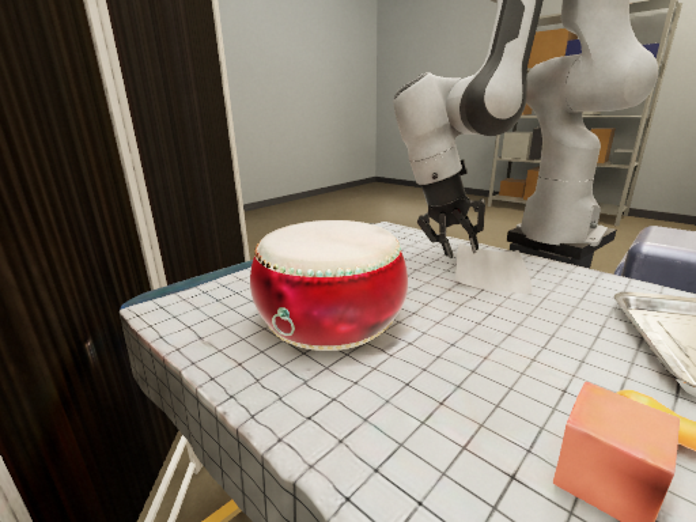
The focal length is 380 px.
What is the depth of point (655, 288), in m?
0.685
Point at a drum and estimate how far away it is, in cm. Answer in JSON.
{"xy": [294, 280], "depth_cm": 47.1}
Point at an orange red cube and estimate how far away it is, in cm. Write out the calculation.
Pixel: (613, 441)
Edges: (597, 508), (638, 402)
Size in the image = √((638 − 597)² + (508 − 402)²) = 114 px
Real size ≈ 9.5 cm
Depth = focal length × real size ÷ size in the image = 380 × 9.5 ÷ 114 = 31.7 cm
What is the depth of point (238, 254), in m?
1.418
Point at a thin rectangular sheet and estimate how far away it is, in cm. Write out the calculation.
Pixel: (471, 272)
Edges: (456, 264), (528, 273)
Size in the image = √((528 − 456)² + (273 − 264)²) = 73 px
Real size ≈ 13.9 cm
Depth = focal length × real size ÷ size in the image = 380 × 13.9 ÷ 73 = 72.4 cm
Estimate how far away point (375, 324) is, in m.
0.503
